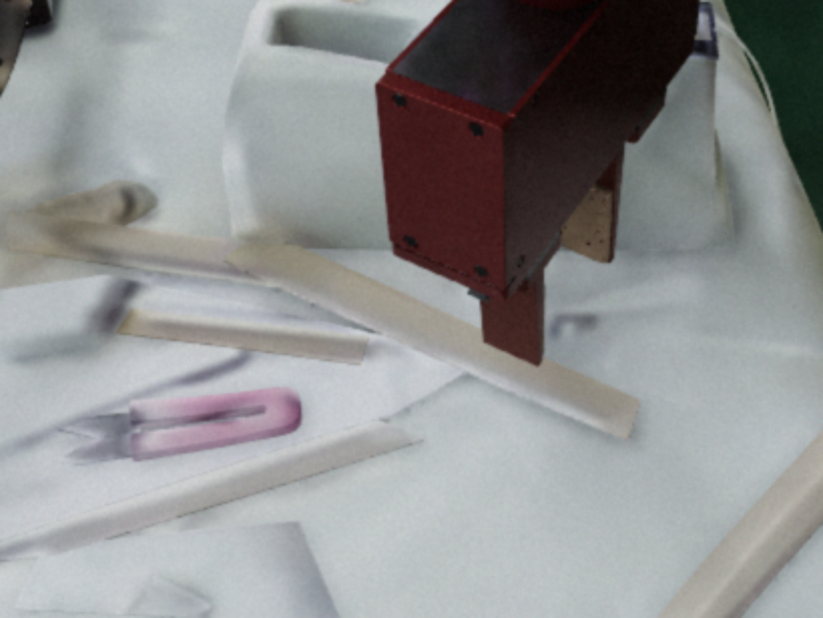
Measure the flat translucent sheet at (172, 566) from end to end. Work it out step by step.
True span ~ 11.0 cm
Edge pixels: (36, 558), (322, 576)
Span in the image = sqrt((322 - 36)**2 + (576 - 558)**2) = 287 px
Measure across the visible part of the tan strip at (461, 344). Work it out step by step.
True span ~ 19.4 cm
Edge pixels: (240, 245), (634, 422)
Span in the image = sqrt((634 - 240)**2 + (422 - 245)**2) = 432 px
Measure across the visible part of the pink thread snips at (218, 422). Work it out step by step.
True span ~ 9.0 cm
Edge pixels: (82, 435), (302, 415)
Span in the image = sqrt((302 - 82)**2 + (435 - 415)**2) = 221 px
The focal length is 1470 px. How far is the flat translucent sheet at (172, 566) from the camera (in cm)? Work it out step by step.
Depth = focal length * true span / span in the image = 1470 * 11.0 / 287 = 56.3 cm
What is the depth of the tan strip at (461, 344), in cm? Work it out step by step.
Depth = focal length * true span / span in the image = 1470 * 19.4 / 432 = 66.0 cm
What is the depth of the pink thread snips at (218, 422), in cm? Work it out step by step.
Depth = focal length * true span / span in the image = 1470 * 9.0 / 221 = 59.9 cm
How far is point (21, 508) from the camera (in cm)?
57.0
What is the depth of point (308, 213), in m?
0.66
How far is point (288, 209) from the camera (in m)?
0.66
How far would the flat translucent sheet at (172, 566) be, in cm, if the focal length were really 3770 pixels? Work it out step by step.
Depth = focal length * true span / span in the image = 3770 * 11.0 / 287 = 144.5 cm
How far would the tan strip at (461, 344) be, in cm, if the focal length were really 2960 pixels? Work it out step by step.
Depth = focal length * true span / span in the image = 2960 * 19.4 / 432 = 132.9 cm
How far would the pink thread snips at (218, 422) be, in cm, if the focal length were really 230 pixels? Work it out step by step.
Depth = focal length * true span / span in the image = 230 * 9.0 / 221 = 9.4 cm
